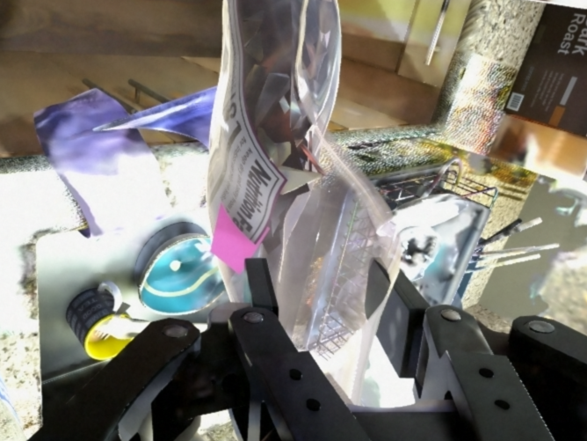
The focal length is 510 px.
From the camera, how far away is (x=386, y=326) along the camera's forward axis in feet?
0.502

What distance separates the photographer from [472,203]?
0.993 m

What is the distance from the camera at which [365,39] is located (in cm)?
122.5

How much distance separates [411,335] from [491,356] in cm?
3.2

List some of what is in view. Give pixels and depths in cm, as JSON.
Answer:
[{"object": "teal bowl", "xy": [166, 289], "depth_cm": 92.9}]

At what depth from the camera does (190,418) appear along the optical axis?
0.113m

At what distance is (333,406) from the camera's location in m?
0.087

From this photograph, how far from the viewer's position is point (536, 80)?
1161 millimetres

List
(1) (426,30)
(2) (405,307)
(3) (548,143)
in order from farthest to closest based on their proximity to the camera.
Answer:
(3) (548,143), (1) (426,30), (2) (405,307)

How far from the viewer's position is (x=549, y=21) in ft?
3.707

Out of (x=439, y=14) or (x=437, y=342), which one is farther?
(x=439, y=14)

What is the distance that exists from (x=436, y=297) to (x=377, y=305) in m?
0.955

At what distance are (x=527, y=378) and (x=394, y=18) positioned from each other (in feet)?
3.792

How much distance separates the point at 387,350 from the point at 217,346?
5.6 centimetres

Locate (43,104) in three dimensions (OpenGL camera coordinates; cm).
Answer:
(-42.0, 19.5, -82.7)

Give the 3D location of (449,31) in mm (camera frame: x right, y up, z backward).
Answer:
(305, 374, -1083)

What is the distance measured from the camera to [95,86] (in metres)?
0.854

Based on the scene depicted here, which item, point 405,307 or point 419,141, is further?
point 419,141
